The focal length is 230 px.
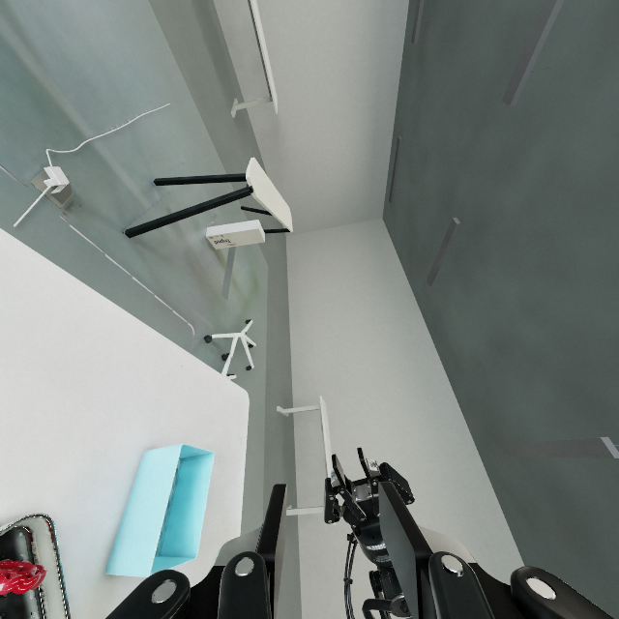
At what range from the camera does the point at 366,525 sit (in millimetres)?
345

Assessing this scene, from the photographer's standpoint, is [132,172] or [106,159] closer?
[106,159]

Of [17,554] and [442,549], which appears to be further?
[17,554]

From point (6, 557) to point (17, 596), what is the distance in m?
0.040

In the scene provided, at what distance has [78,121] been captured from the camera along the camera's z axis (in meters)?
1.136

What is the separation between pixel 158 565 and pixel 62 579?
0.122 metres

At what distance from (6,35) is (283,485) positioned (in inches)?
71.61

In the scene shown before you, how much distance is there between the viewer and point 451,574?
0.200 ft

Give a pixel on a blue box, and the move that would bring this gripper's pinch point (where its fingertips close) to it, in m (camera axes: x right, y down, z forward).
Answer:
[164, 485], offset (-0.216, 0.159, 0.221)

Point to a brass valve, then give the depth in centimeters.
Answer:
[25,573], 19.0 centimeters

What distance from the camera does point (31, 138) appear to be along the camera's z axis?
0.927 metres

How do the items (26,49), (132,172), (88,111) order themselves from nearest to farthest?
(26,49)
(88,111)
(132,172)

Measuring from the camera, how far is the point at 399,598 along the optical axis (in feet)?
1.150

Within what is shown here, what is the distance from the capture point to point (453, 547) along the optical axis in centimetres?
7.4

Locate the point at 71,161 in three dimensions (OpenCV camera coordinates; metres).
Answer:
(-1.105, -0.688, 1.068)

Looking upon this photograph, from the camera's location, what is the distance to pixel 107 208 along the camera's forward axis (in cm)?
122.0

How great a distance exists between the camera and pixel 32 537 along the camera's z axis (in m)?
0.225

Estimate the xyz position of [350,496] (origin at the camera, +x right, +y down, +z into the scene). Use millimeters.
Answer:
(58, 266, 327)
